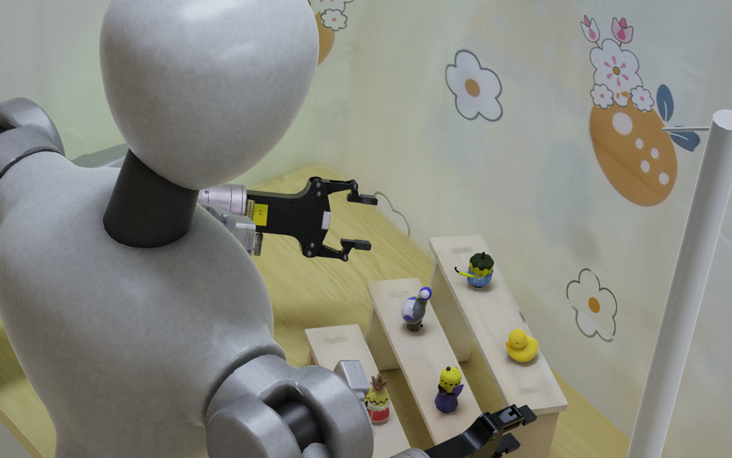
<question>I want the one farther from the camera, point (396, 448) or point (640, 450). Return JSON.</question>
<answer>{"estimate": "point (396, 448)"}</answer>
<question>Where along the depth axis is point (172, 71), counting from the camera? [m] Return JSON.</question>
<answer>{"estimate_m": 2.37}</answer>
<question>I want to know how far the yellow duck figurine @ (517, 338) is from the camera. [m] Return JSON.</question>
<answer>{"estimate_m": 2.98}</answer>
